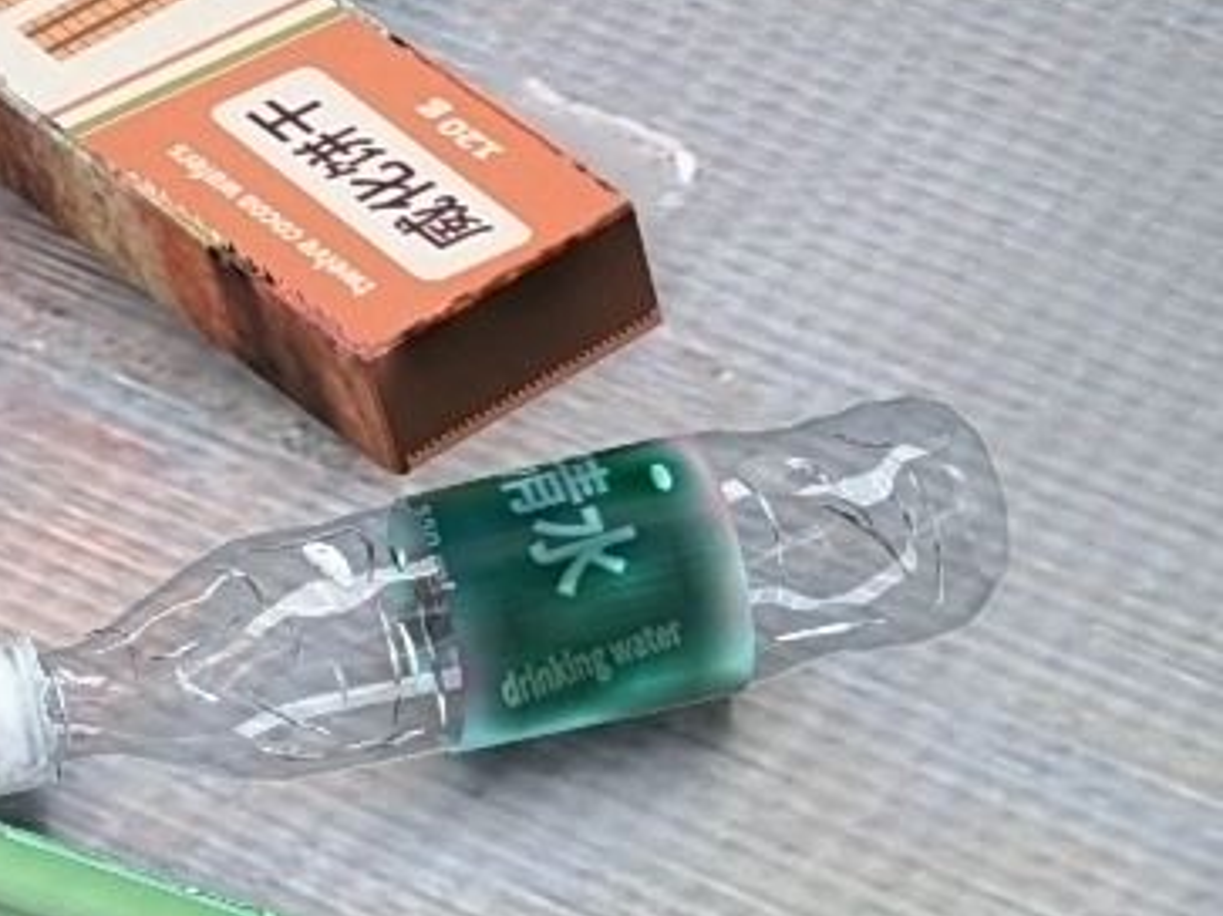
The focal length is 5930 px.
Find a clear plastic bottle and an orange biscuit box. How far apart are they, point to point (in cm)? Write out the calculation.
Clear plastic bottle: at (907, 489), depth ≈ 129.2 cm
Orange biscuit box: at (251, 197), depth ≈ 140.5 cm
Gap in the image plane ≈ 15.5 cm
Depth gap = 140.5 - 129.2 = 11.3 cm
Total distance = sqrt(gap in the image plane^2 + depth gap^2) = sqrt(15.5^2 + 11.3^2) = 19.2 cm
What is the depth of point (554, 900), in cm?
128.3
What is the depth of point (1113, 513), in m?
1.36
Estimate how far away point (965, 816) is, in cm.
129.5
